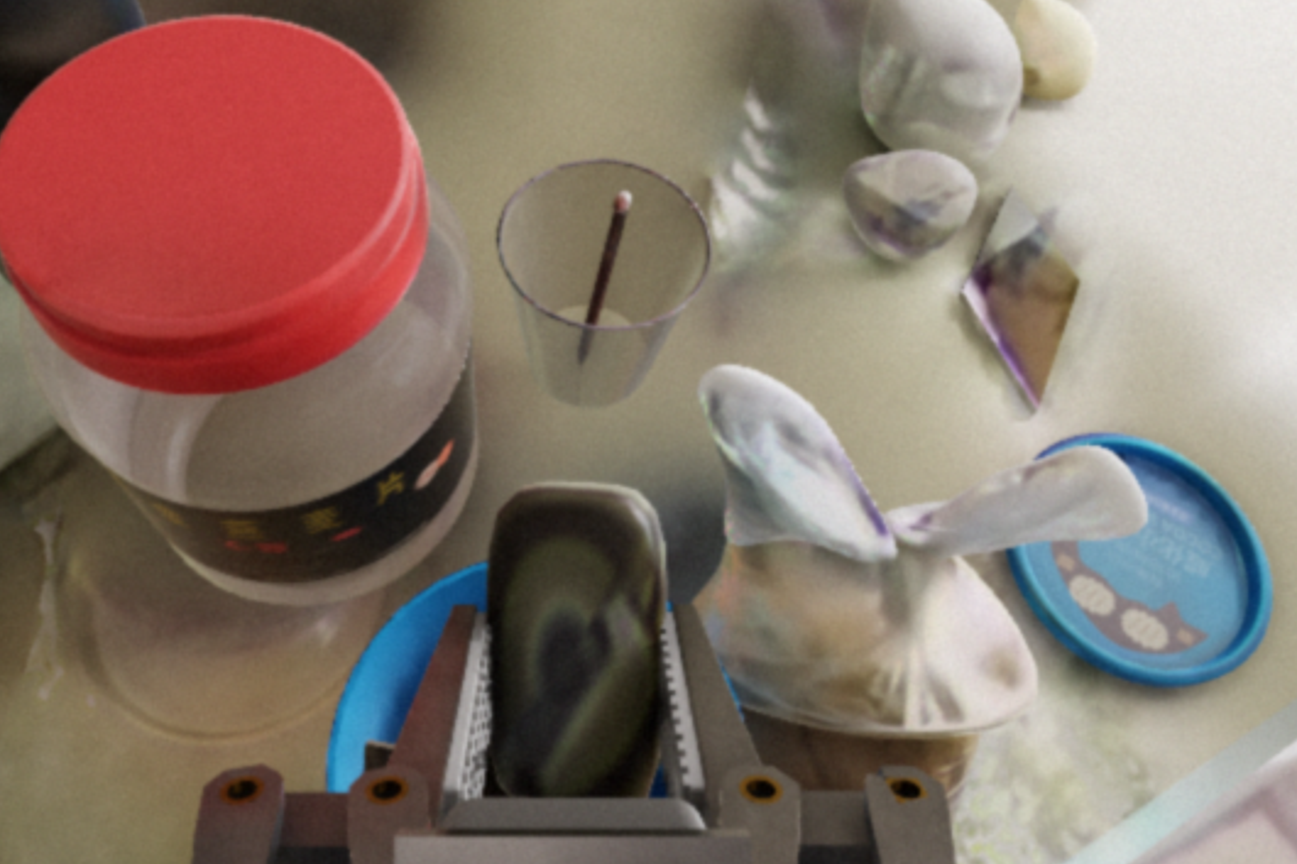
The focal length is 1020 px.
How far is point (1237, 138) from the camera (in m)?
0.600
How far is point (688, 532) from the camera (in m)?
0.452
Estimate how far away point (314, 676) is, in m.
0.410
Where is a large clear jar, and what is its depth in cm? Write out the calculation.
Pixel: (128, 184)
Edges: (7, 272), (416, 136)
Span in pixels = √((416 - 7)² + (272 - 136)²) = 431 px
Physical span ≈ 11.3 cm
Distance = focal length × physical span / span in pixels = 1020 × 11.3 / 431 = 26.7 cm
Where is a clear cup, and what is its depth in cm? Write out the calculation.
Pixel: (630, 268)
Edges: (580, 161), (642, 381)
Span in pixels = √((642 - 580)² + (381 - 161)²) = 229 px
Physical span ≈ 10.2 cm
Distance = focal length × physical span / span in pixels = 1020 × 10.2 / 229 = 45.4 cm
